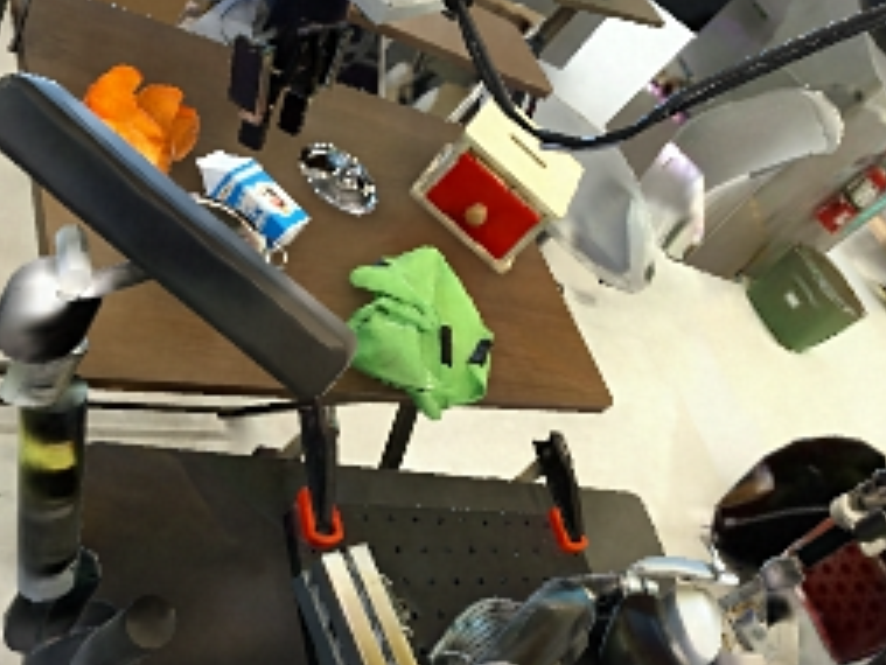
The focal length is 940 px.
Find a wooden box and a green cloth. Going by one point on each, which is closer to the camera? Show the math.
Wooden box: pixel (464, 187), depth ≈ 106.4 cm
Green cloth: pixel (428, 362), depth ≈ 89.9 cm
Comparison: 89.9 < 106.4
Closer to the camera: green cloth
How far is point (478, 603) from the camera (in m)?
0.720
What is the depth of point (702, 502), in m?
2.438
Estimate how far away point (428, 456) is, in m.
1.877
